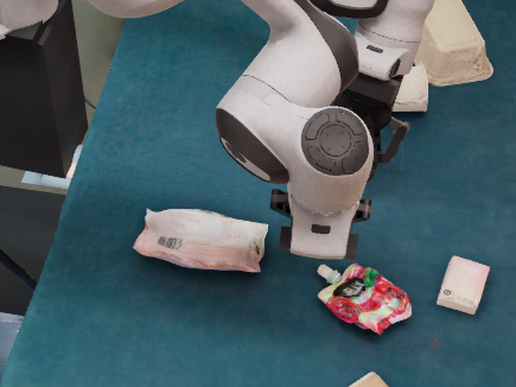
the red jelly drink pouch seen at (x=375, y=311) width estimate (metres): 0.1
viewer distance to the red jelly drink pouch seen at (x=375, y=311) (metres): 1.3
